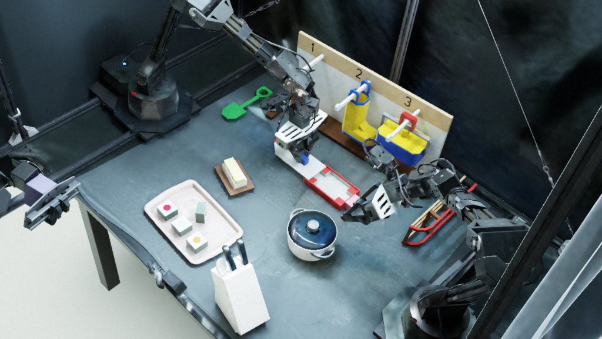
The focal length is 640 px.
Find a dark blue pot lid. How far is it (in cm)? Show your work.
Location: (318, 236)
Endpoints: (288, 230), (336, 230)
Apparent size = 336 - 288 = 48 px
Physical size ≈ 11.3 cm
Distance = focal length * physical size / apparent size = 640 * 11.3 / 48 = 150.7 cm
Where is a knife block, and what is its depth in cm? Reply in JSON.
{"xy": [247, 302], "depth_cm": 132.1}
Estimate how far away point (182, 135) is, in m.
1.724
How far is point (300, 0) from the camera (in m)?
1.786
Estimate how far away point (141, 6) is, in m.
1.745
